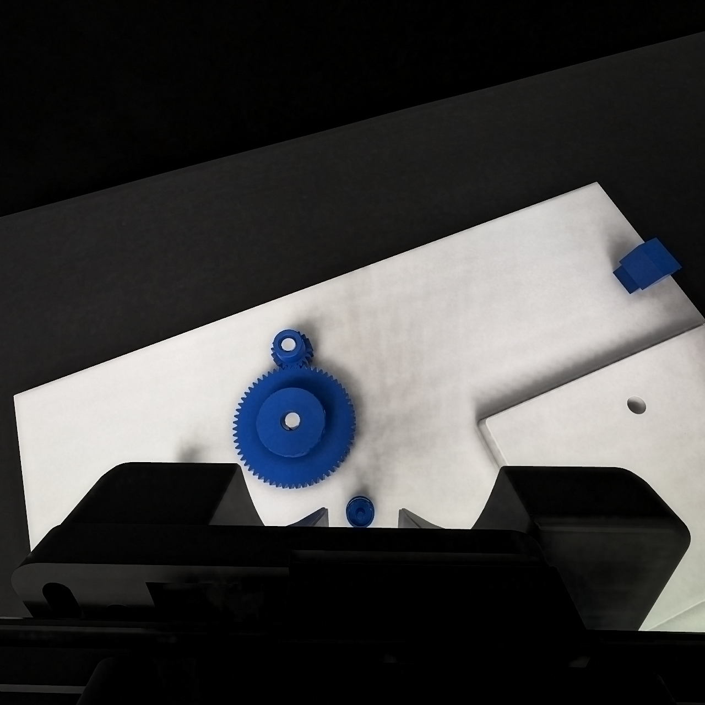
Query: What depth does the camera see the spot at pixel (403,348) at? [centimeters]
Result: It's 21.1 cm away.
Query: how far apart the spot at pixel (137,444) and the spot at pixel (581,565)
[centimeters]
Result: 20.8 cm
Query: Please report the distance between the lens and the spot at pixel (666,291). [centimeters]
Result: Around 22.0 cm.
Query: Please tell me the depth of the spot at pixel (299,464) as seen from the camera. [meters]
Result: Around 0.182 m.
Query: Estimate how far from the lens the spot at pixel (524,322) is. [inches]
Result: Its depth is about 8.5 in.
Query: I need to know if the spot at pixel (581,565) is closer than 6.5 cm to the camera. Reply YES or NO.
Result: YES
